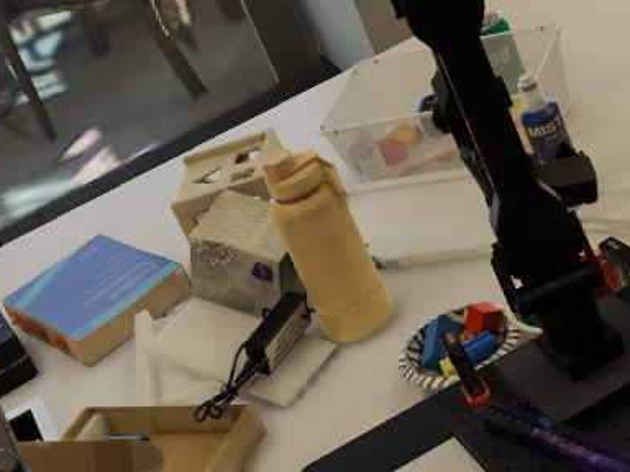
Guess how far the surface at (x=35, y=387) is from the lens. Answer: 8.0 ft.
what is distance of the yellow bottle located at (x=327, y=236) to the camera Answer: 7.1 ft.
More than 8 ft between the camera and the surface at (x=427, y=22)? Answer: No.
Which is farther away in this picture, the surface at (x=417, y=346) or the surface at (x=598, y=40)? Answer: The surface at (x=598, y=40).
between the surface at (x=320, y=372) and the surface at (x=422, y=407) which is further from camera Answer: The surface at (x=320, y=372).
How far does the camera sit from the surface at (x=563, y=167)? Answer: 6.2 ft.
